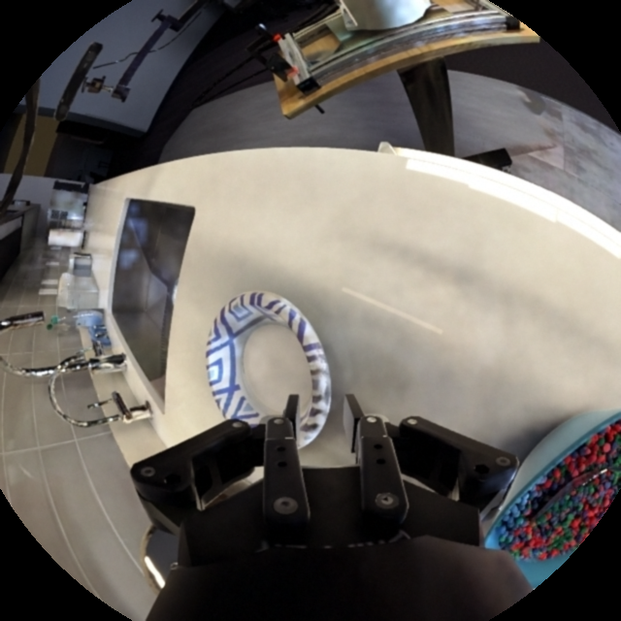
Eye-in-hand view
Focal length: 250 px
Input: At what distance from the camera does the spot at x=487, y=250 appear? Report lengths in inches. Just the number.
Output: 5.5
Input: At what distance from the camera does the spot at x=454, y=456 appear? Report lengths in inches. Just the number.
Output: 2.8
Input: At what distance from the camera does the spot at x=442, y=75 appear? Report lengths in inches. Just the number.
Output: 11.0
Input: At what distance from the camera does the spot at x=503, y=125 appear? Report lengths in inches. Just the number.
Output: 26.0
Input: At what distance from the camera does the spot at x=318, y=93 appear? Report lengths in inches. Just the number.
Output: 14.0
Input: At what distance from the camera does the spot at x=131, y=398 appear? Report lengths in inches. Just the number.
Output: 20.0
